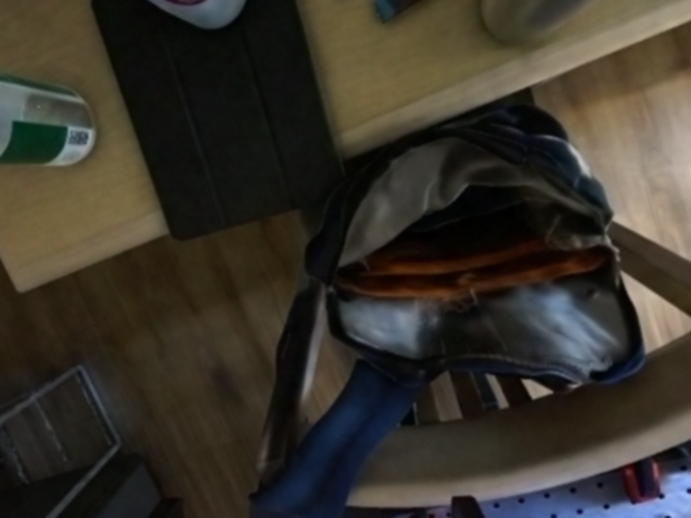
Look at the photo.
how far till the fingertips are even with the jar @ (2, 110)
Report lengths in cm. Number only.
15.5
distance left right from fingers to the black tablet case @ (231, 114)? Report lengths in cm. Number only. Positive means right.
-8.9
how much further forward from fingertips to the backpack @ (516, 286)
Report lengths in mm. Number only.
246
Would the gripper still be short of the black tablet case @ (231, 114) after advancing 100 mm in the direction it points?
yes
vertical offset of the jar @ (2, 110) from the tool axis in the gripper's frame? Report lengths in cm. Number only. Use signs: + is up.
20.7
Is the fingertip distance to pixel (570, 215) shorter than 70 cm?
yes
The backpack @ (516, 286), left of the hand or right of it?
right
